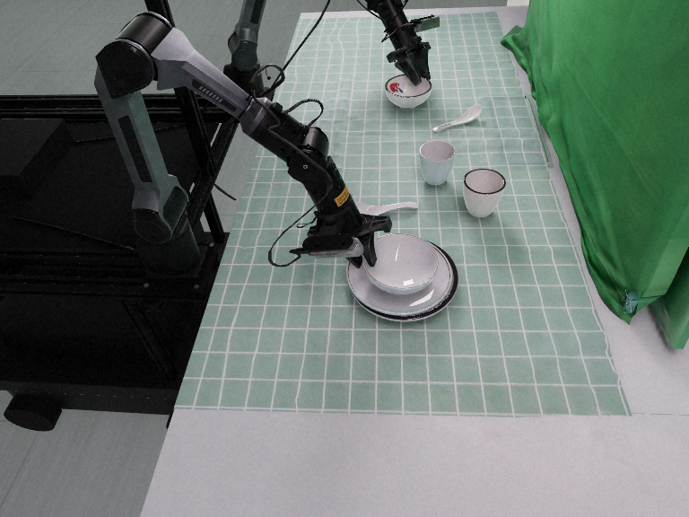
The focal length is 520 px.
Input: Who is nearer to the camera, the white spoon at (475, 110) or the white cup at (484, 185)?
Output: The white cup
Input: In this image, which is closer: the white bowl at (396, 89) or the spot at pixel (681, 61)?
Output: The spot at pixel (681, 61)
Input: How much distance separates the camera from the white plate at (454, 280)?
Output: 87.1 cm
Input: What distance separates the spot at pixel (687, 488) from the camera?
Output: 65.0 cm
